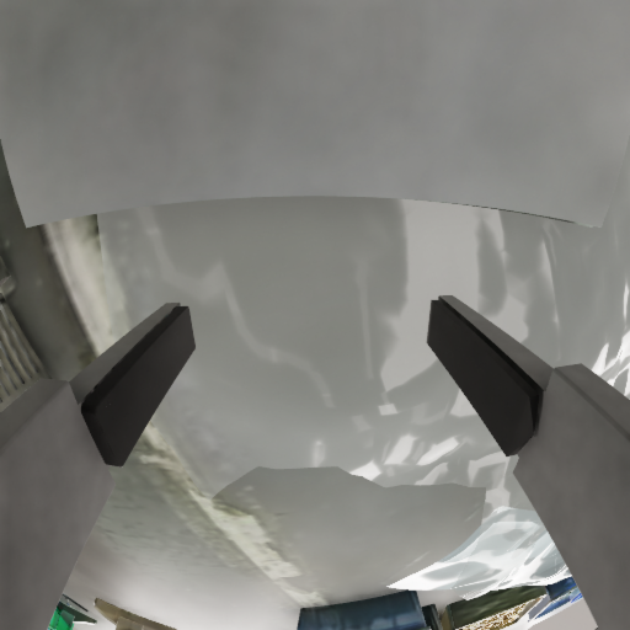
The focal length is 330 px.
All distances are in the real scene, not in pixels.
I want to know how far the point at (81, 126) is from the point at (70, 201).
2.8 cm
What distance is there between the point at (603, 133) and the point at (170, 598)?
53.6 cm
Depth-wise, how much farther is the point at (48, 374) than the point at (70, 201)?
5.5 cm
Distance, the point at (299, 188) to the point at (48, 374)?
17.3 cm
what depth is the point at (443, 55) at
6.6 cm
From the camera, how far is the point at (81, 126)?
7.2 cm
